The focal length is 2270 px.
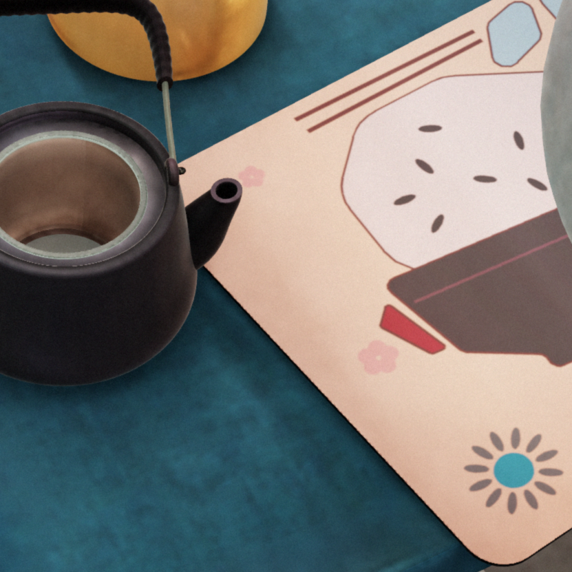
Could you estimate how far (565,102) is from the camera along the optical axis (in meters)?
0.427

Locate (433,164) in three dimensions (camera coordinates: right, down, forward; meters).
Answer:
(0.057, -0.047, 0.880)

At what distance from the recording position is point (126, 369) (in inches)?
31.16

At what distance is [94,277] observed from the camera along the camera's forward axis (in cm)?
75.6

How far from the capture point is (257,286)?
0.836 metres

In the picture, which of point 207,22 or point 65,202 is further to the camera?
point 207,22

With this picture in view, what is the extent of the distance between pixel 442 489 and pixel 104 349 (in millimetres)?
126

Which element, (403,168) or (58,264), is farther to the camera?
(403,168)

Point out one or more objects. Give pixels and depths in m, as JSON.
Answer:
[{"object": "black teapot", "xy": [60, 329], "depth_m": 0.769}, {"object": "container", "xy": [52, 177], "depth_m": 0.812}]

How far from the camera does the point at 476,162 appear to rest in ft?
2.896

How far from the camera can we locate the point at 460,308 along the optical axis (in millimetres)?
838

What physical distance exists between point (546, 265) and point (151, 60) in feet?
0.571

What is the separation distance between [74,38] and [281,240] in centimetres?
12.4

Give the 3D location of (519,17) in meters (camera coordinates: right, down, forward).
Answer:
(0.096, -0.110, 0.934)

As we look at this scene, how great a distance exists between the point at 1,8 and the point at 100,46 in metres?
0.098

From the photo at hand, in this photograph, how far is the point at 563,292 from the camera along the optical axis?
0.846m

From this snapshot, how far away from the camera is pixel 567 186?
0.431 metres

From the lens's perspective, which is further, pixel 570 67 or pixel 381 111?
pixel 381 111
